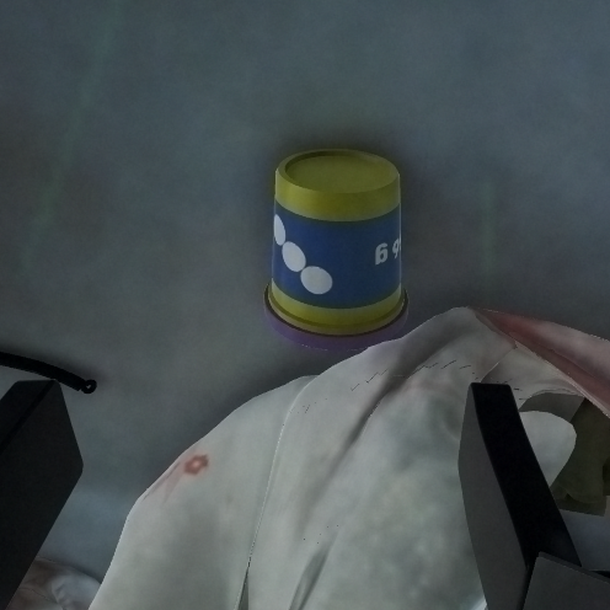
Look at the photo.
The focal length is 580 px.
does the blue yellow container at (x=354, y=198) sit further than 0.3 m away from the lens no
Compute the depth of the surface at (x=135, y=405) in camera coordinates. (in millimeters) Roughly 299 mm.
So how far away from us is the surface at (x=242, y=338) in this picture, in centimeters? Depth: 26.0 cm.
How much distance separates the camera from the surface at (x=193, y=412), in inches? I'd estimate 11.9 in.
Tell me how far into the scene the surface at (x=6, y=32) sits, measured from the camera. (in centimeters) It's about 17.2 cm away.
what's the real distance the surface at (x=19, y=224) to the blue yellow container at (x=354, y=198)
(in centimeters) It's about 13.3 cm.
